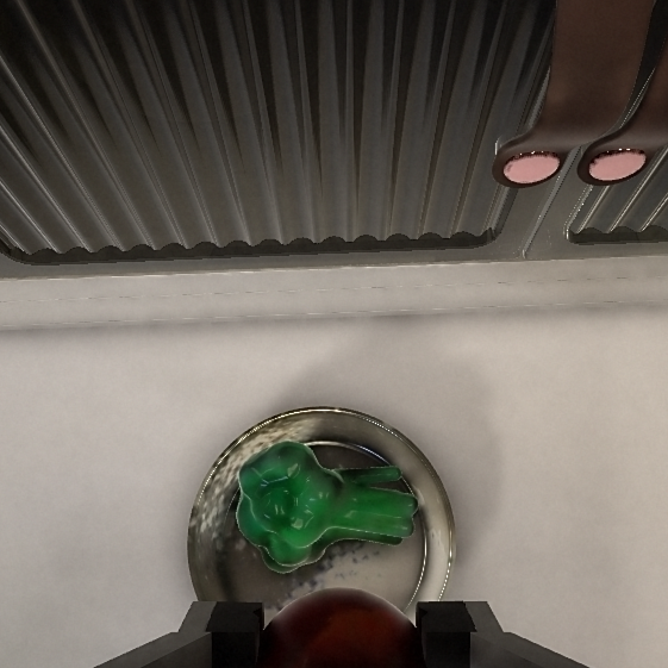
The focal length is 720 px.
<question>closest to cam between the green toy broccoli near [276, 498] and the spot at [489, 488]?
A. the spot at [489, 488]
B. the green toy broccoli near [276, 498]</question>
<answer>B. the green toy broccoli near [276, 498]</answer>
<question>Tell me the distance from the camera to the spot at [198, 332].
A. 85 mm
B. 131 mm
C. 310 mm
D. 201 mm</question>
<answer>C. 310 mm</answer>
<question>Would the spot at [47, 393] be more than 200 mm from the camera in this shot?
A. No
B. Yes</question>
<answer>B. Yes</answer>
